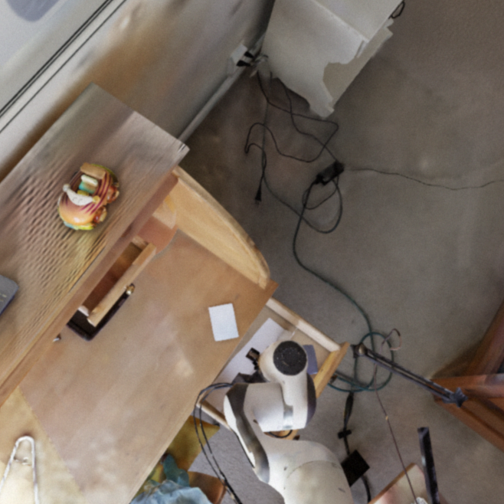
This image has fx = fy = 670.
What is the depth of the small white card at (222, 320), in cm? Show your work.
Actual size ≈ 8.5 cm
Endpoints: (220, 305), (226, 339)
Apparent size = √((226 - 220)² + (339 - 305)²) = 35 px
Distance from the camera = focal length · actual size / apparent size = 670 · 8.5 / 35 = 162.7 cm
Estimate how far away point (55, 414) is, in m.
1.56
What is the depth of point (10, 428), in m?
1.53
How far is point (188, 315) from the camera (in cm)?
166.8
